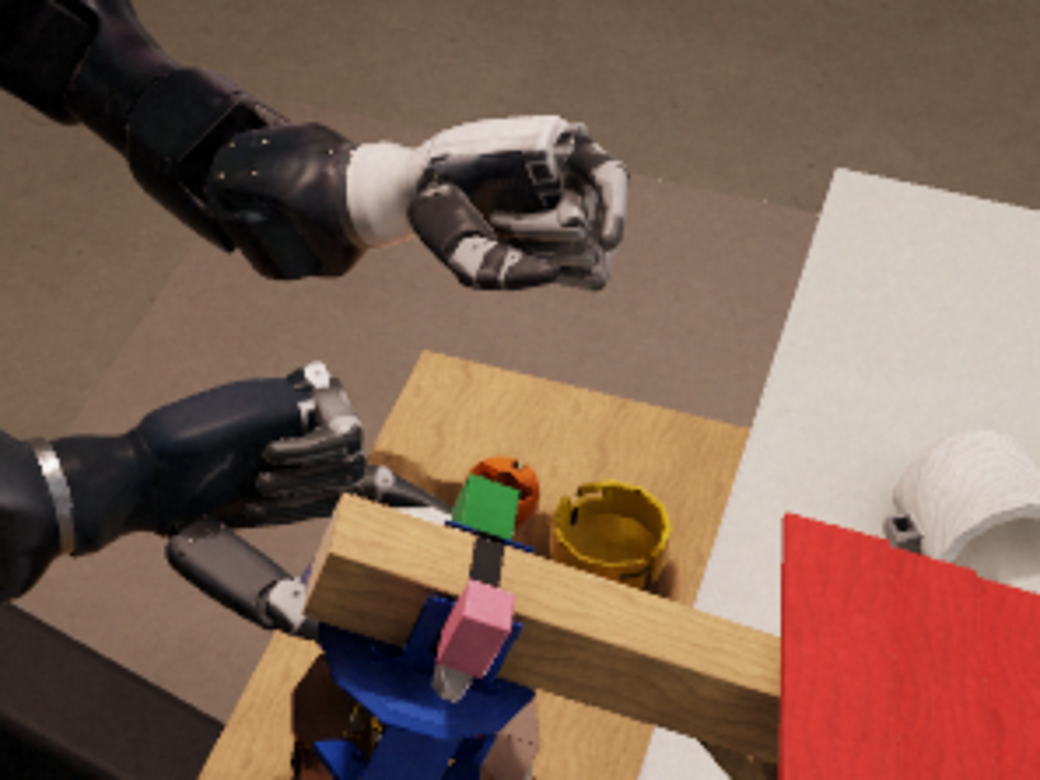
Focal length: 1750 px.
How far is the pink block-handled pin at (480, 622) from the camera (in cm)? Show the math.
Real size: about 2.9 cm
Edges: (456, 671), (497, 588)
Apparent size = sqrt((497 - 456)^2 + (671 - 588)^2) = 93 px
Depth = focal length * real size / apparent size = 1750 * 2.9 / 93 = 54.6 cm
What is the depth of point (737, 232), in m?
2.39
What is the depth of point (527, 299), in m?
2.28
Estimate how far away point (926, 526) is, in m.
0.97
